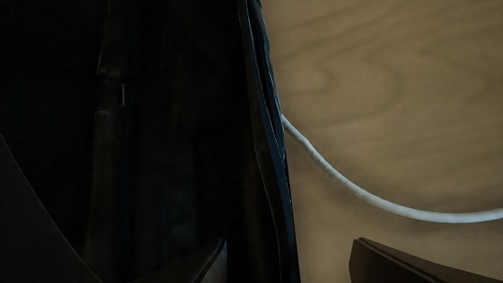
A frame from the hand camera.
How far is the white charging cable at pixel column 290, row 128 displaced sideways from the gripper fingers? Answer in a sentence. Answer: I need to move sideways to line up with the white charging cable at pixel column 290, row 128, and the move is 3 mm to the right.
How far away along the pointing direction is the white charging cable at pixel column 290, row 128 from the gripper fingertips? Answer in a sentence. Answer: Along the gripper's pointing direction, the white charging cable at pixel column 290, row 128 lies ahead of the fingertips by 52 mm.
Range to point column 314, row 138? Answer in a sentence. Answer: Measured from the camera, point column 314, row 138 is 178 mm away.
How far left or right should I steer the arm to line up with point column 466, row 203? Answer in a sentence. Answer: Centering the tool tip on point column 466, row 203 calls for a sideways translation of 64 mm to the right.
How far would the fingers have to move in a straight line to touch point column 284, row 181? Tell me briefly. Answer: Distance from the fingertips to point column 284, row 181: 19 mm.
how far is point column 466, row 203 in front of gripper along the direction its pointing
Answer in a sentence. Answer: The approach depth from the fingertips to point column 466, row 203 is about 37 mm.
From the wrist camera view, is point column 314, row 138 on the gripper's left side? Answer: no
